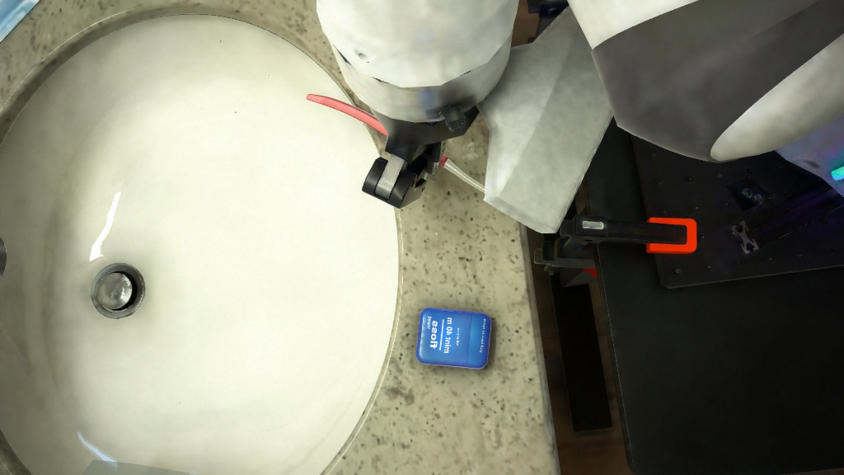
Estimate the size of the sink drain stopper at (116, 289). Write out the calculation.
True span ~ 3.6 cm
Opposite edges: (98, 299), (130, 282)
Span in pixels = sqrt((130 - 98)**2 + (299 - 282)**2) = 36 px
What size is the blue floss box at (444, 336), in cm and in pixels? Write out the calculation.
True span ~ 5.2 cm
Opposite edges: (417, 334), (489, 341)
Span in pixels = sqrt((489 - 417)**2 + (341 - 334)**2) = 72 px
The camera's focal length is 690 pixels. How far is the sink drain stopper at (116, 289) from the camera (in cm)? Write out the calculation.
Distance from the camera = focal length * true span / span in pixels = 690 * 3.6 / 36 = 69.0 cm
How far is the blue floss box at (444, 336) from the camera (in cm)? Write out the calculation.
Distance from the camera = focal length * true span / span in pixels = 690 * 5.2 / 72 = 49.8 cm
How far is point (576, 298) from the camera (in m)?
1.306
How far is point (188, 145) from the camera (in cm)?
68.3
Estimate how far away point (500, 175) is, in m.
0.327
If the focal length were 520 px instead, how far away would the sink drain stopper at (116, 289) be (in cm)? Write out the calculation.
Distance from the camera = focal length * true span / span in pixels = 520 * 3.6 / 36 = 52.0 cm
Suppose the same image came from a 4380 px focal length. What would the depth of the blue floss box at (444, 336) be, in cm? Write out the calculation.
Distance from the camera = focal length * true span / span in pixels = 4380 * 5.2 / 72 = 316.3 cm
